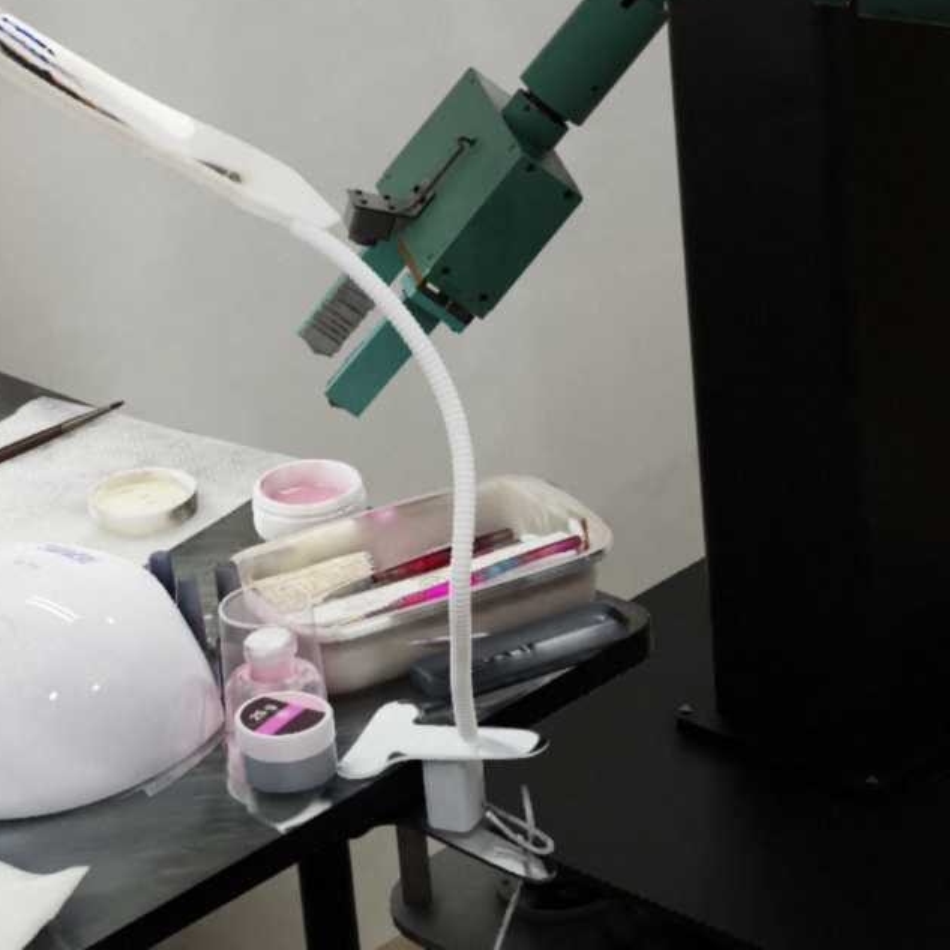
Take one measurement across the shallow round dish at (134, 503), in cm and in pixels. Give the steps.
Real span ≈ 6.3 cm
Endpoints: (90, 511), (198, 493)
Span in the image = √((198 - 90)² + (511 - 493)²) = 109 px
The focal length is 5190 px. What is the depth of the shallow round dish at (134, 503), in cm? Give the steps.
Distance = focal length · real span / span in the image = 5190 · 6.3 / 109 = 300.0 cm
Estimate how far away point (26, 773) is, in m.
2.679
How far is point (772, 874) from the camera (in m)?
3.252
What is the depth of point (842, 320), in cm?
321.3
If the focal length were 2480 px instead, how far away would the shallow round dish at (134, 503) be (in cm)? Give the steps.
Distance = focal length · real span / span in the image = 2480 · 6.3 / 109 = 143.3 cm
